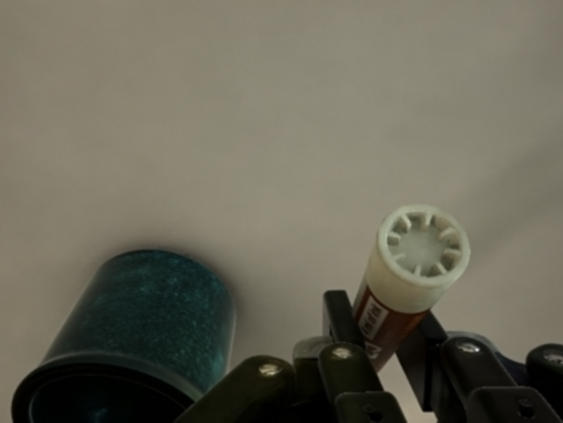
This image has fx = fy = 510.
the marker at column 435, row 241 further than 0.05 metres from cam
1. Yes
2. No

1

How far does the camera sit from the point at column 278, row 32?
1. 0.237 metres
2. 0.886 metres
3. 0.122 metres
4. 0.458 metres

1

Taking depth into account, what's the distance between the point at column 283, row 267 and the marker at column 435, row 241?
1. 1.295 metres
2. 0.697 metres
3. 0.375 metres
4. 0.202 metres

4

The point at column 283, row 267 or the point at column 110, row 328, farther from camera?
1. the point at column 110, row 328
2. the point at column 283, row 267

2

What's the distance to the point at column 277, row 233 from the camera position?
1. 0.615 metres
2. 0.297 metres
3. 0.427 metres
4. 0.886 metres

2

